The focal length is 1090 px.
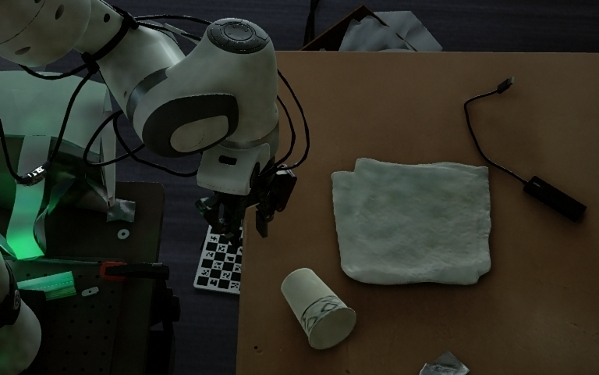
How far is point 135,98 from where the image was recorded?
3.997ft

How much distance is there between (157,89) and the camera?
1.204 m

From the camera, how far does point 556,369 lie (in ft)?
4.760

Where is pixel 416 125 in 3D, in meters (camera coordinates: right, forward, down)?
(0.182, 1.707, -0.097)

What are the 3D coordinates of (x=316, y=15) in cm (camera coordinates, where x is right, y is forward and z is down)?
(4.7, 309.2, -48.7)

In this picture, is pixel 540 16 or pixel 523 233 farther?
pixel 540 16

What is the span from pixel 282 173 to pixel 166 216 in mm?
1275

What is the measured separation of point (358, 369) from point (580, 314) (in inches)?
12.65

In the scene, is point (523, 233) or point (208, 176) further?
point (523, 233)

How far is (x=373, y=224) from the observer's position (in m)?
1.578

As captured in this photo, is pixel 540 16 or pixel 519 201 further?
pixel 540 16

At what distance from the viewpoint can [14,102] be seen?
1686mm

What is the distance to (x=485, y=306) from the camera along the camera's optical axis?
4.950 ft

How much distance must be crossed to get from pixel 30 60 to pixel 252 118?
0.298m

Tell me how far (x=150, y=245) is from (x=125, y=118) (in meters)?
1.247

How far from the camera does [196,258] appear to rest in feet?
8.486

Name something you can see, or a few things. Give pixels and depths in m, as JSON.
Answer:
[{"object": "white towel", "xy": [379, 244], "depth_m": 1.558}]

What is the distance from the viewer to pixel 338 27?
275.1 centimetres
